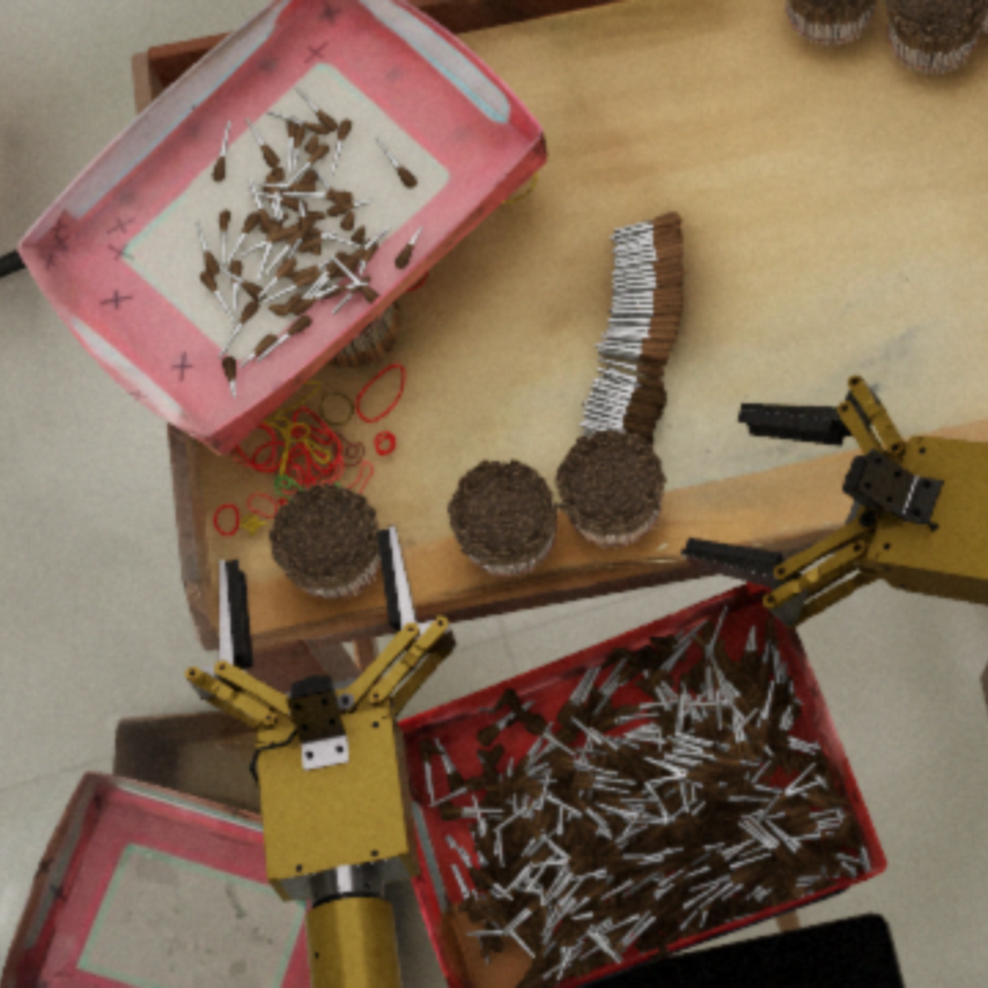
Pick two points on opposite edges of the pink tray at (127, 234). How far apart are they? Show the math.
Real span ≈ 34.7 cm
Edge pixels: (97, 361), (455, 36)
Apparent span = √((455 − 97)² + (361 − 36)²) = 484 px
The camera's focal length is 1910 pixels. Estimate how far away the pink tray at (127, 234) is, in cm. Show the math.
Distance = focal length × real span / apparent span = 1910 × 34.7 / 484 = 136.9 cm
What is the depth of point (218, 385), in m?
1.32
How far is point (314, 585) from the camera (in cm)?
127.1
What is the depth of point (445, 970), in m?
1.38
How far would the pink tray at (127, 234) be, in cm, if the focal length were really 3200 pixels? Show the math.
Distance = focal length × real span / apparent span = 3200 × 34.7 / 484 = 229.4 cm
